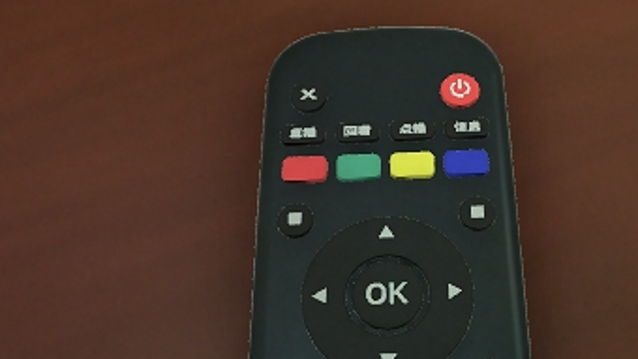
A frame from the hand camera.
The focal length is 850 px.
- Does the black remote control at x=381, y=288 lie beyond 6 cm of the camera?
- Yep.
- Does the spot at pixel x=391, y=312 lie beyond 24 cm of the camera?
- Nope.
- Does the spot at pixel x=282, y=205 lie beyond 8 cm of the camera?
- Yep.
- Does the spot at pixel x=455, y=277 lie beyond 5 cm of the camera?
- Yep.
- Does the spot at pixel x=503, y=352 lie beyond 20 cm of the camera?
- Nope.
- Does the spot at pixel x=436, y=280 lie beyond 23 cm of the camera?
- Nope.
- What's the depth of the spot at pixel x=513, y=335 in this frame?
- 12.4 cm.
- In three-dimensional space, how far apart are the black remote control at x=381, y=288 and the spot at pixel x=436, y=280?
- 0.8 cm.
